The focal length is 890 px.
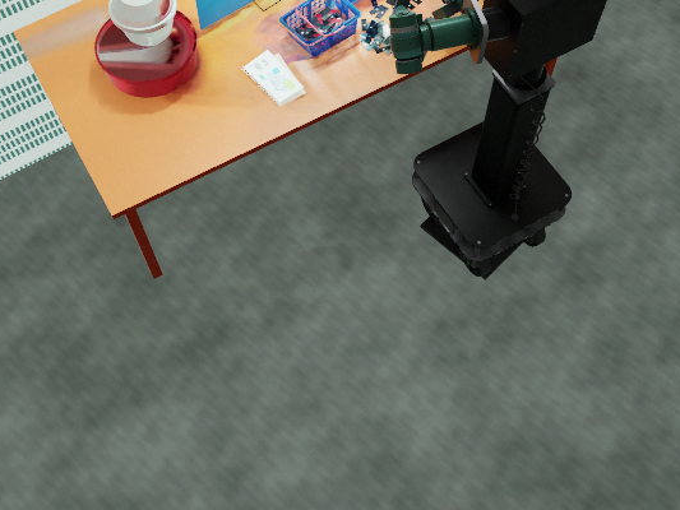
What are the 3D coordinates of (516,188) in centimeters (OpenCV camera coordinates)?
(66.5, -25.3, 334.9)

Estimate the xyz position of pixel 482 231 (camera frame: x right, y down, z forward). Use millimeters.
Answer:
(530, -88, 3284)

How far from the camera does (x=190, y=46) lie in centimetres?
311.9

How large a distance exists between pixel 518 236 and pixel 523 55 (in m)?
1.004

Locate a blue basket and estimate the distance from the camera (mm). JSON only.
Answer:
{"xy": [333, 42], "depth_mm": 3218}

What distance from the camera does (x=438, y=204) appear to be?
338.1cm

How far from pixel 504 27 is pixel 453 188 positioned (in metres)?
1.004

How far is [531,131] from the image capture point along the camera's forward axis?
294.4cm

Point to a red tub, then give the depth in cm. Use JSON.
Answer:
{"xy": [132, 75], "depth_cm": 306.0}

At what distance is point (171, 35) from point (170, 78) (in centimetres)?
19.3

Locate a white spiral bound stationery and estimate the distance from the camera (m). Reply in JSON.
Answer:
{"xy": [278, 77], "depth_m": 3.142}

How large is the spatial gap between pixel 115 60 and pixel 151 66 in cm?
13.1

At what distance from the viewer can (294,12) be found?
3.195m

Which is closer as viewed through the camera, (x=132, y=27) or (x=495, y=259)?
(x=132, y=27)

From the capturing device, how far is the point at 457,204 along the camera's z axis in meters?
3.338

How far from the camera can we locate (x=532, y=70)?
2721 mm

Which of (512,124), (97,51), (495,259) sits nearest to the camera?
(512,124)

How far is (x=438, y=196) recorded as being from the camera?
11.005ft

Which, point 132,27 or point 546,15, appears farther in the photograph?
point 132,27

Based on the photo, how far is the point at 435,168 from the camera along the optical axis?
341.3 centimetres
